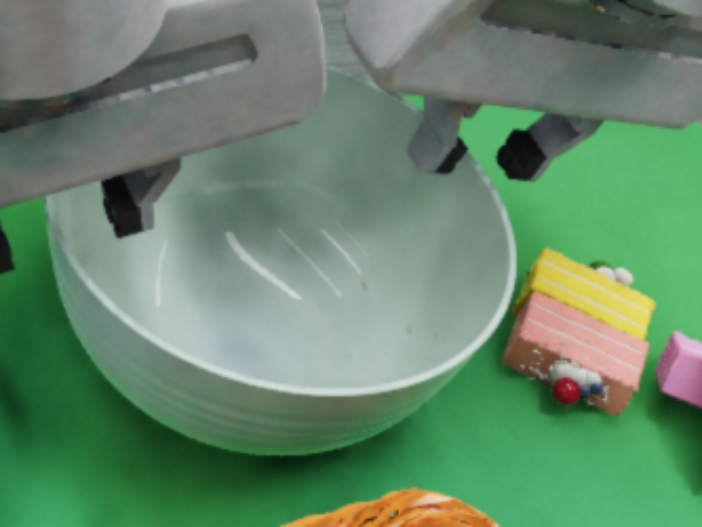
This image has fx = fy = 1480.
The yellow cake at (574,279) has a depth from the camera of 29.1 inches.
Between the salmon pink cake at (568,336) and the yellow cake at (574,279), the distance is 1.6 inches.
In the comparison between the salmon pink cake at (568,336) and pixel (220,7), the closer to the camera is pixel (220,7).
The distance from the camera to pixel (410,260) is 27.2 inches.
In this image, the depth of pixel (121,199) is roughly 21.9 inches.
Of the pair pixel (496,87) and pixel (334,72), the one farther out is pixel (334,72).
The picture puts pixel (515,344) at a depth of 27.8 inches.
